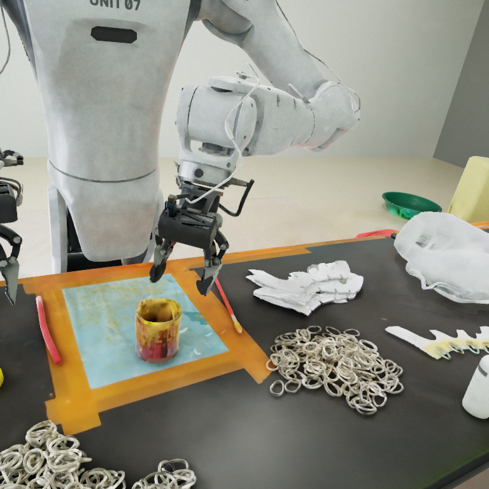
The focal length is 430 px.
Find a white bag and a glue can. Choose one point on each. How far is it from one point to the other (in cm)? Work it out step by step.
White bag: at (448, 255), depth: about 93.3 cm
Glue can: at (159, 318), depth: about 66.7 cm
Difference in the image plane: about 58.3 cm
Depth difference = 93.3 - 66.7 = 26.6 cm
Total distance = sqrt(difference in the image plane^2 + depth difference^2) = sqrt(58.3^2 + 26.6^2) = 64.1 cm
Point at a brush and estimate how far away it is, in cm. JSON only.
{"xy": [44, 333], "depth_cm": 63.9}
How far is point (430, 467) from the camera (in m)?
0.530
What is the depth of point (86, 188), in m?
0.824
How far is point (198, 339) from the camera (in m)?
0.689
